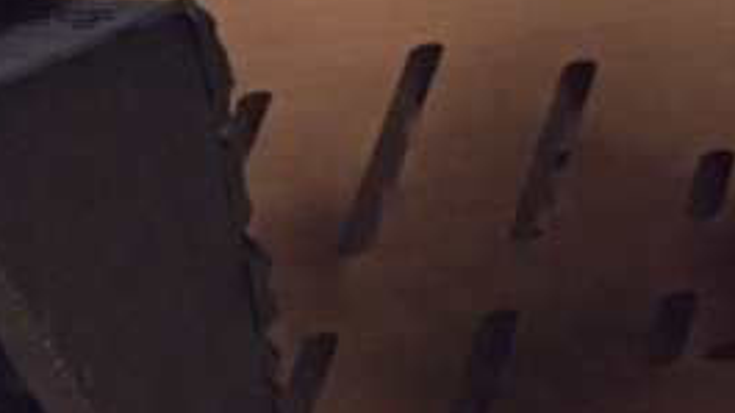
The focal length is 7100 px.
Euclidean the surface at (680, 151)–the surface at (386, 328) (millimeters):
34
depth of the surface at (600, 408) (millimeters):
561
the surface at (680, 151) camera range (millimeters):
601
